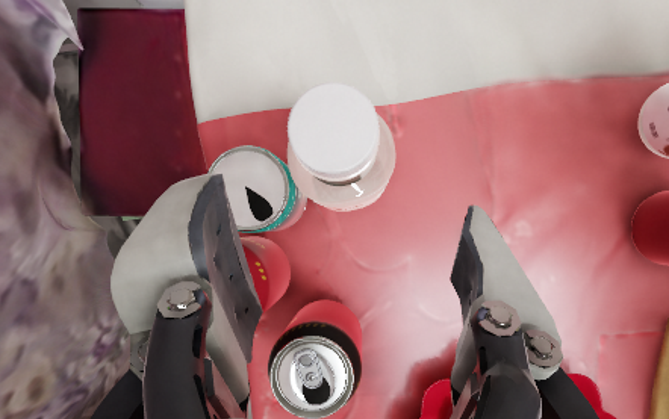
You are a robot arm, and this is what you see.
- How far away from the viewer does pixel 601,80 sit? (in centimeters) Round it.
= 37
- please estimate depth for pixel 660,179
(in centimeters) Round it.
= 36
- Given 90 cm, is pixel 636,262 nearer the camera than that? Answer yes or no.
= Yes
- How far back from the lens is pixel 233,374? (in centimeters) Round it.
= 10
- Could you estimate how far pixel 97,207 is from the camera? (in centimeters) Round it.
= 64
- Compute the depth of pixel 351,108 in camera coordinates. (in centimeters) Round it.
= 18
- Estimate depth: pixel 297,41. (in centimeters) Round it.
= 39
